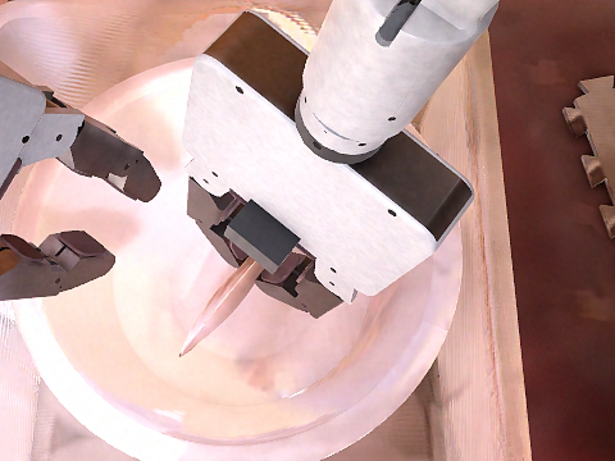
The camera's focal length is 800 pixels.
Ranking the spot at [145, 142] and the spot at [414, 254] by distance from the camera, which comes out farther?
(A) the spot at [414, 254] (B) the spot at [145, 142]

(B) the spot at [145, 142]

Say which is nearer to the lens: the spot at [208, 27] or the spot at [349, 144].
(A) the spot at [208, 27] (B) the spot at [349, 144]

(B) the spot at [349, 144]

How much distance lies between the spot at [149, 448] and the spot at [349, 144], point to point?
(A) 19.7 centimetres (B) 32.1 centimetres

(B) 32.1 centimetres

